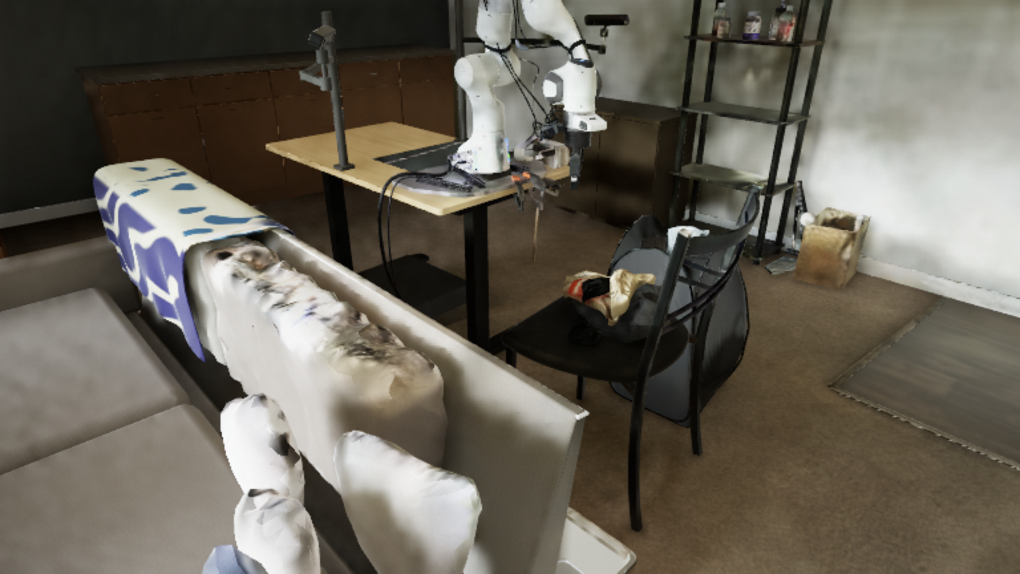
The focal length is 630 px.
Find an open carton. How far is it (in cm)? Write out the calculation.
Position in the image: (817, 255)
Opposite edges: (802, 240), (860, 254)
Apparent size = √((860 − 802)² + (254 − 240)²) = 60 px
Actual size ≈ 31.6 cm
Depth = focal length × actual size ÷ apparent size = 630 × 31.6 ÷ 60 = 331.8 cm
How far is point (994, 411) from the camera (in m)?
2.26
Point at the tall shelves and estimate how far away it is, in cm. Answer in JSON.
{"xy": [692, 170], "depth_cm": 361.2}
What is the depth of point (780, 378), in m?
2.45
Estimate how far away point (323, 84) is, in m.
1.68
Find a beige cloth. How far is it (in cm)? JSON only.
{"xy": [626, 281], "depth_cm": 182.4}
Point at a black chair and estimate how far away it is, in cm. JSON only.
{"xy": [558, 320], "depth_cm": 188.7}
